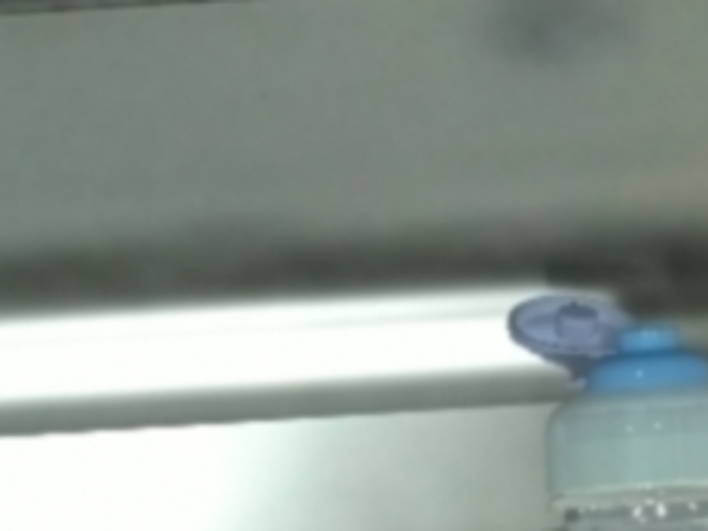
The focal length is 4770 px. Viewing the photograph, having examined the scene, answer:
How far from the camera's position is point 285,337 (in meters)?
0.761

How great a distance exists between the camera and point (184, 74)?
679 millimetres

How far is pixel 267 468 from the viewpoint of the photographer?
76.1cm

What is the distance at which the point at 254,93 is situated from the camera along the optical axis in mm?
690

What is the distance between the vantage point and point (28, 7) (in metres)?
0.644

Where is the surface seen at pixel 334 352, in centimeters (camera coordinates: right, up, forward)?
(-0.3, -1.4, 76.1)

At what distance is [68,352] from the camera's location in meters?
0.763

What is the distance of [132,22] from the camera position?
652mm

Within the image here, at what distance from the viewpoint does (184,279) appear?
75.9cm

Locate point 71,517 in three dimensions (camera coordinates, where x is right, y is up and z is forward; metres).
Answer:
(-0.045, -0.040, 0.763)

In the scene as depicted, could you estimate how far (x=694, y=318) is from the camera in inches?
29.85
